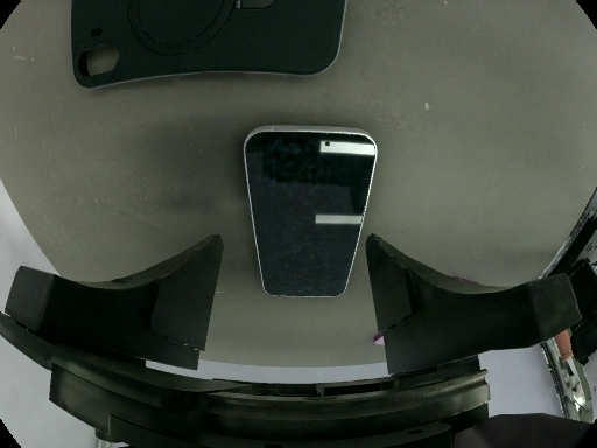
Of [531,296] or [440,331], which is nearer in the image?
[531,296]

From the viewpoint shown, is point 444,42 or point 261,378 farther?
point 261,378

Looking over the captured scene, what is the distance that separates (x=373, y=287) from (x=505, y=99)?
14.8 cm

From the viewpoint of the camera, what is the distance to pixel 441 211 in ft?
0.527

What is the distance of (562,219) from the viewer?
0.163 m

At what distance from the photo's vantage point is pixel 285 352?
324mm

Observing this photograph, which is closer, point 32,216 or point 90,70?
point 90,70

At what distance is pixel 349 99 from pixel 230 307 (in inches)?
8.71

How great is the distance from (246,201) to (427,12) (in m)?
0.156

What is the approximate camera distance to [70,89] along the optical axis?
0.311 ft

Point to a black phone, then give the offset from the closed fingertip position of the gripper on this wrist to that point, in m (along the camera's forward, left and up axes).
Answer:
(323,173), offset (-0.009, -0.017, 0.031)

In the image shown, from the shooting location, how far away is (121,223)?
169 millimetres

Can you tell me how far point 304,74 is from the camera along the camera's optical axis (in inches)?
3.81

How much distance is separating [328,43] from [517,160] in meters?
0.160

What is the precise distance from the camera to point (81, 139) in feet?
0.391

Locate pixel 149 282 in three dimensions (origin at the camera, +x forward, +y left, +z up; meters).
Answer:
(0.073, 0.052, -0.021)

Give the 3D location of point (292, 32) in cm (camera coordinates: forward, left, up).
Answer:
(8.3, 0.3, 8.2)

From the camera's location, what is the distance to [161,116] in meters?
0.117
